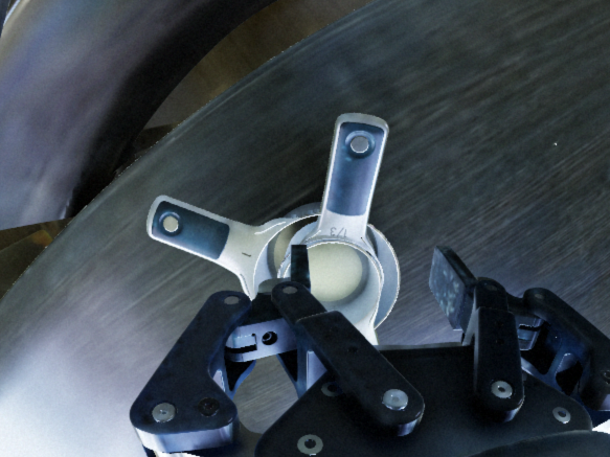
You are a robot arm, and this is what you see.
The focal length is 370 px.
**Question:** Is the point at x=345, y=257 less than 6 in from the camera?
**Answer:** no

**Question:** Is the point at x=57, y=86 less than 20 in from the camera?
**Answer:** yes

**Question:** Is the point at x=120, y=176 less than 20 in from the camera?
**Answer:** yes

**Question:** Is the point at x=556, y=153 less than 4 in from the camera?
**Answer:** no

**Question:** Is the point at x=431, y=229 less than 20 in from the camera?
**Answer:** yes

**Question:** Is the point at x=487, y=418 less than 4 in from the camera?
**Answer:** yes

